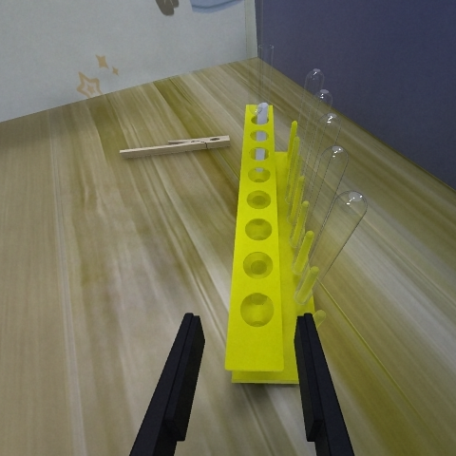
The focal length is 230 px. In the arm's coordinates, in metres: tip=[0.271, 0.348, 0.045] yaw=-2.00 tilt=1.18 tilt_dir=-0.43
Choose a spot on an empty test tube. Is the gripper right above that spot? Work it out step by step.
Empty test tube: pixel (311, 225)
Where the gripper would land: (250, 337)
Offset right in the image: about 0.043 m
Offset up in the image: about 0.074 m
Image right, in the arm's axes = (cos(yaw), sin(yaw)) = (cos(-2.00), sin(-2.00)) = (-0.416, -0.909)
Image up, in the arm's axes = (-sin(yaw), cos(yaw)) = (0.909, -0.416)
Move = offset right * image right + offset up * image up = 0.043 * (-0.416, -0.909) + 0.074 * (0.909, -0.416) = (0.049, -0.070) m
New position = tip + move = (0.271, 0.348) + (0.049, -0.070) = (0.320, 0.278) m
Length of the move = sqrt(0.049^2 + (-0.070)^2) = 0.085 m
Lined up (within 0.02 m)? 0.085 >= 0.02, so no
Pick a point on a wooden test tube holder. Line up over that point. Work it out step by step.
Wooden test tube holder: pixel (221, 141)
Where the gripper would land: (250, 337)
Offset right in the image: about -0.056 m
Offset up in the image: about 0.308 m
Image right, in the arm's axes = (cos(yaw), sin(yaw)) = (cos(-2.00), sin(-2.00)) = (-0.416, -0.909)
Image up, in the arm's axes = (-sin(yaw), cos(yaw)) = (0.909, -0.416)
Move = offset right * image right + offset up * image up = -0.056 * (-0.416, -0.909) + 0.308 * (0.909, -0.416) = (0.303, -0.077) m
New position = tip + move = (0.271, 0.348) + (0.303, -0.077) = (0.574, 0.271) m
Length of the move = sqrt(0.303^2 + (-0.077)^2) = 0.313 m
Already lined up (within 0.02 m)? 0.313 >= 0.02, so no
